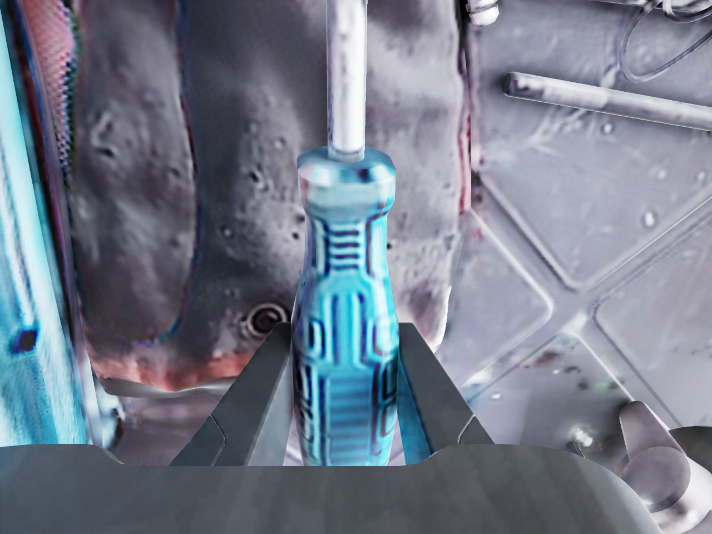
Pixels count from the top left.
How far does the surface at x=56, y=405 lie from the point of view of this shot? About 13.1 centimetres.
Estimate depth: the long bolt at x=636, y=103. About 16.0 centimetres.
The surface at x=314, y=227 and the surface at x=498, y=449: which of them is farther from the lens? The surface at x=314, y=227.
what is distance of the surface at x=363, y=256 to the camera About 11.9 centimetres.
